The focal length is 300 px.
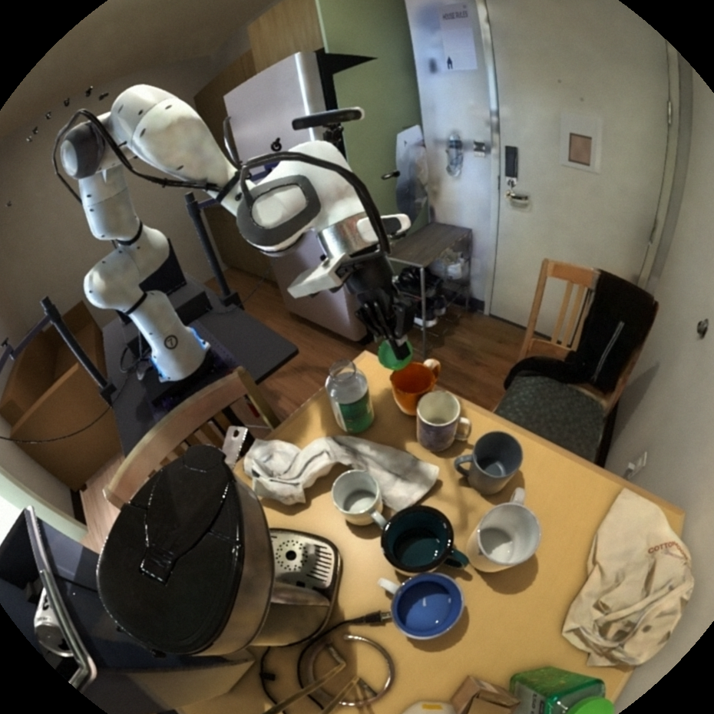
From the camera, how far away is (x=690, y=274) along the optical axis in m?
0.596

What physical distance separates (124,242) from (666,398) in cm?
161.9

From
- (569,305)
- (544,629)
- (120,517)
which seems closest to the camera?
(120,517)

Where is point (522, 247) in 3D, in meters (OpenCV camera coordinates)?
(0.983, -0.654, 1.535)

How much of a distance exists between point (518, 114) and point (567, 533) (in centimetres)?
175.1

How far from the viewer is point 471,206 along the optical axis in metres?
1.620

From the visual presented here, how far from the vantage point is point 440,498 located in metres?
0.484

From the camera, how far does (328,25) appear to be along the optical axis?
74.4cm

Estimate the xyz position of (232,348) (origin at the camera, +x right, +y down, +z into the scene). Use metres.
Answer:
(-0.392, -0.028, 0.897)

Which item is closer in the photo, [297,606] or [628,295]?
[297,606]

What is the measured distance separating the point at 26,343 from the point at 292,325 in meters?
1.867

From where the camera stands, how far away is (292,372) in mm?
1918

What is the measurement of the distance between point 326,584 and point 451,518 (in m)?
0.238

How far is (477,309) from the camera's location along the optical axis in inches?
81.83

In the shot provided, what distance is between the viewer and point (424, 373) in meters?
0.611

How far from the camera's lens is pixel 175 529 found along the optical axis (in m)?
0.197

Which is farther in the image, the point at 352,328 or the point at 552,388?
the point at 352,328
